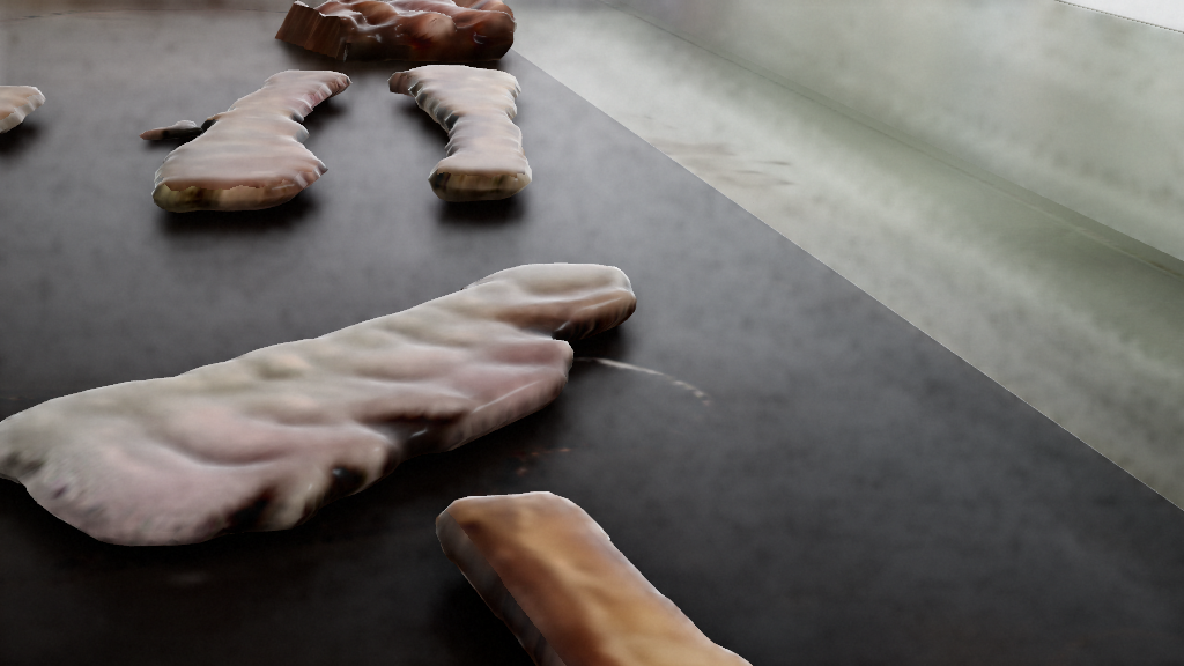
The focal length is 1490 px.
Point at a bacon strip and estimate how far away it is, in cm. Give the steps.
Position in the image: (473, 367)
Endpoints: (37, 502), (572, 349)
Size in the image = sqrt((572 - 37)^2 + (502 - 349)^2) = 556 px
True size ≈ 9.2 cm
Distance from the camera = focal length * true size / size in the image = 1490 * 9.2 / 556 = 24.7 cm
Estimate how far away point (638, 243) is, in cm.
35.1
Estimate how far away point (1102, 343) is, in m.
0.322
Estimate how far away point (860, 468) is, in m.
0.241
